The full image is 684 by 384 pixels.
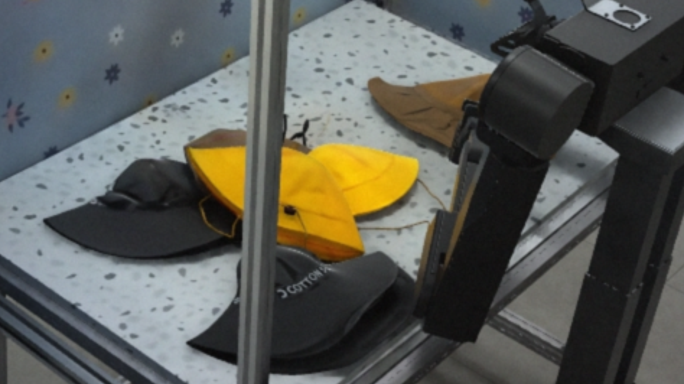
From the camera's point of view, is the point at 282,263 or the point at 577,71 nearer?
the point at 577,71

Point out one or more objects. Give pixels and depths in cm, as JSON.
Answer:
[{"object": "dark grey bucket hat", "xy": [153, 207], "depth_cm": 245.3}]

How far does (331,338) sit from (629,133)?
52.2cm

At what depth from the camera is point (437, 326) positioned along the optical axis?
222.0cm

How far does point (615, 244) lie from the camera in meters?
2.223

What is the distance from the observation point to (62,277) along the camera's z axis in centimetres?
231.9

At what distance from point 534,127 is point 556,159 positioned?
78.0 cm

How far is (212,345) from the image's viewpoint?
2212mm

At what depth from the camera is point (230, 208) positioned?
241.8 cm

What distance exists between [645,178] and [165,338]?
2.405 feet

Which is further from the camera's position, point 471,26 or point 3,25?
point 471,26

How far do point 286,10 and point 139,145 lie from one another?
41.35 inches

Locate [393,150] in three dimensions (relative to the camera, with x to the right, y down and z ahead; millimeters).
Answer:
(91, -73, 2709)

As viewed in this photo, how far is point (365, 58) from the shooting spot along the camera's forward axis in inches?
116.59

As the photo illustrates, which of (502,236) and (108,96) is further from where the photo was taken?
(108,96)

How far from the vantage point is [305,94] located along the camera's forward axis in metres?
2.828

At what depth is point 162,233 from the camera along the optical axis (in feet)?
7.890

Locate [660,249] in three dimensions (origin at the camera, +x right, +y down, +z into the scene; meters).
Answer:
(0.479, 0.086, 2.294)
